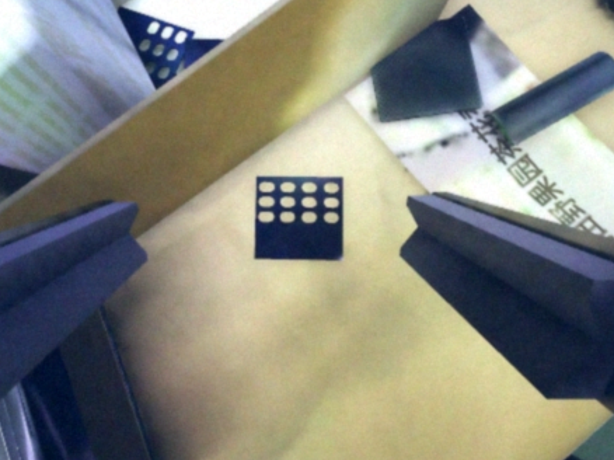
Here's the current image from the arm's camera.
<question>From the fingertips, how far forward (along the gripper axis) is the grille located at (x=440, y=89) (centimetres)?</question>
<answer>About 8.3 centimetres along the axis.</answer>
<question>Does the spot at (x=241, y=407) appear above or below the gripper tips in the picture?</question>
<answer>In the picture, the spot at (x=241, y=407) is below the gripper tips.</answer>
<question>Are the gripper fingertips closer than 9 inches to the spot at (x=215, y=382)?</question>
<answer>Yep.</answer>
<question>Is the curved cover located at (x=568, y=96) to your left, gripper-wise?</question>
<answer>Nope.</answer>
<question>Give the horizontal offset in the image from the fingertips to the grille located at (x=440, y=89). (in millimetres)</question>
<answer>Just about 89 millimetres right.</answer>
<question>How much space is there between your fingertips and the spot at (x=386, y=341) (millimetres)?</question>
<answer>It measures 95 millimetres.</answer>
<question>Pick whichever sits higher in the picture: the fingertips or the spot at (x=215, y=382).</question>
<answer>The fingertips are higher in the picture.</answer>
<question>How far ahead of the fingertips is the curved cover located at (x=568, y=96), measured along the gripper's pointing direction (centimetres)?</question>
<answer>7.6 centimetres forward.</answer>
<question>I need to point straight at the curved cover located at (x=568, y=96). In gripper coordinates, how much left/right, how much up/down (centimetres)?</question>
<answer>It's 15.2 centimetres right and 4.7 centimetres up in the gripper's frame.</answer>
